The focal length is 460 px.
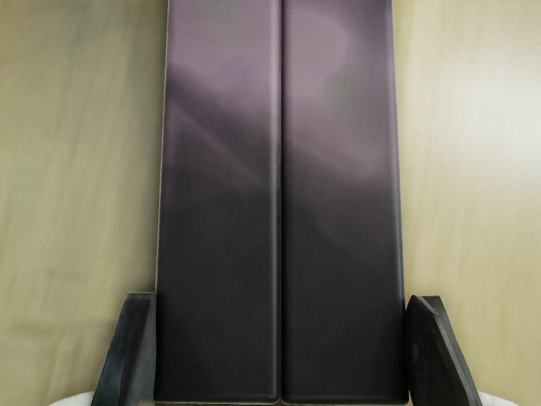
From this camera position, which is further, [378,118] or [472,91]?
[472,91]

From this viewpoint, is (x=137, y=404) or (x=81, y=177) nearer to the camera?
(x=137, y=404)

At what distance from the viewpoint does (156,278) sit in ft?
0.383

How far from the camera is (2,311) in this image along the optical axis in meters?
0.136

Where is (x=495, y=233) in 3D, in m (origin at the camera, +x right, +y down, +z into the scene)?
(0.069, 0.009, 0.140)

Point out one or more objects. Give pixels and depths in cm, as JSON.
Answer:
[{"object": "dark block", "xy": [246, 250], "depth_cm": 11.7}]

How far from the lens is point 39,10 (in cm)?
15.2

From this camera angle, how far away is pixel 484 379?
0.435 ft

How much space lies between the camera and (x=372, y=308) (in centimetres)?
11.5

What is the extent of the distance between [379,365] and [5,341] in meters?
0.107

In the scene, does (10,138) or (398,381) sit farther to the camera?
(10,138)

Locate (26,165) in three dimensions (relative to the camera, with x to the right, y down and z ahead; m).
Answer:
(-0.077, -0.012, 0.144)

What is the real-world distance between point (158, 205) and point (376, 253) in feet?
0.222

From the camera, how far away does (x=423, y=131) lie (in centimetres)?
14.5

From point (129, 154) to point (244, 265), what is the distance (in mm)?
56

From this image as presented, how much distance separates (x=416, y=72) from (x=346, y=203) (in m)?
0.058

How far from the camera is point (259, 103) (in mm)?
123

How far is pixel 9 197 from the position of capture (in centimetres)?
14.2
